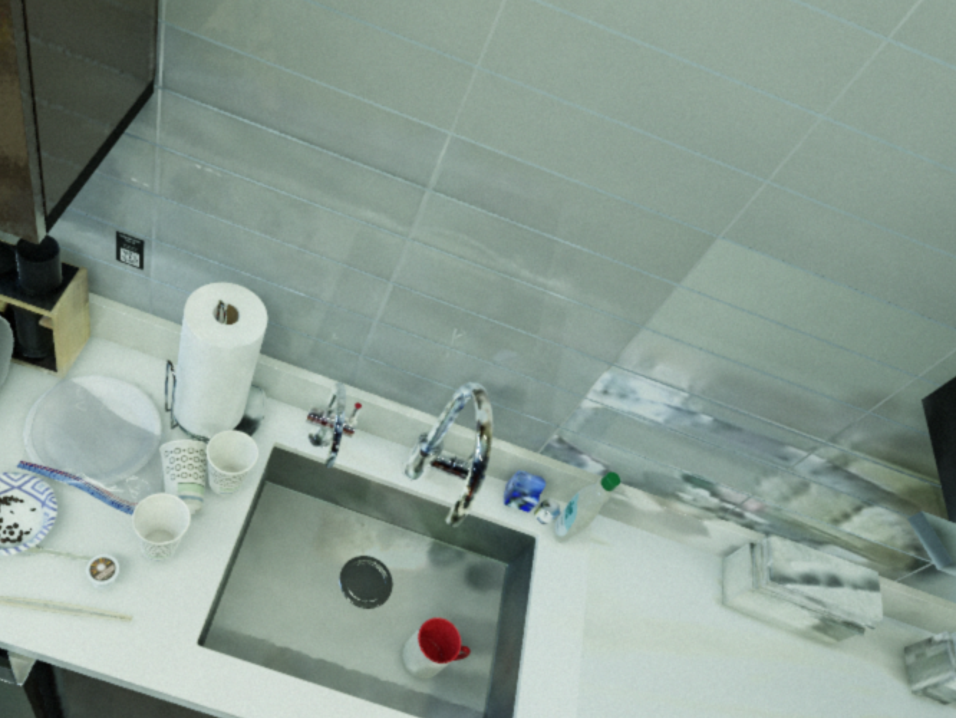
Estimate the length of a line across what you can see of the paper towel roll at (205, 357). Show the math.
True span: about 13.2 cm
Edges: (178, 354), (256, 364)
Span in pixels = sqrt((256 - 178)^2 + (364 - 354)^2) = 79 px
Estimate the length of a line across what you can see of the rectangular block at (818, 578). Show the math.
True span: about 12.6 cm
Edges: (806, 614), (827, 554)
Span in pixels = sqrt((827 - 806)^2 + (614 - 554)^2) = 64 px
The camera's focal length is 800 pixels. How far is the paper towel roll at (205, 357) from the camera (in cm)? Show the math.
Distance from the camera = focal length * true span / span in pixels = 800 * 13.2 / 79 = 133.7 cm
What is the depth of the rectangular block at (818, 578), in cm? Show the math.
Distance from the camera = focal length * true span / span in pixels = 800 * 12.6 / 64 = 157.5 cm
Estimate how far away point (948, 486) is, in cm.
113.9
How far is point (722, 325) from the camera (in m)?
1.239
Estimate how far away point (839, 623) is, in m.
1.581
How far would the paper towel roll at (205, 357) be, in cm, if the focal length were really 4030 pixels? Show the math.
Distance from the camera = focal length * true span / span in pixels = 4030 * 13.2 / 79 = 673.4 cm
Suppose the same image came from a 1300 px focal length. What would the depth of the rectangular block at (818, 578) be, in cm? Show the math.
Distance from the camera = focal length * true span / span in pixels = 1300 * 12.6 / 64 = 255.9 cm
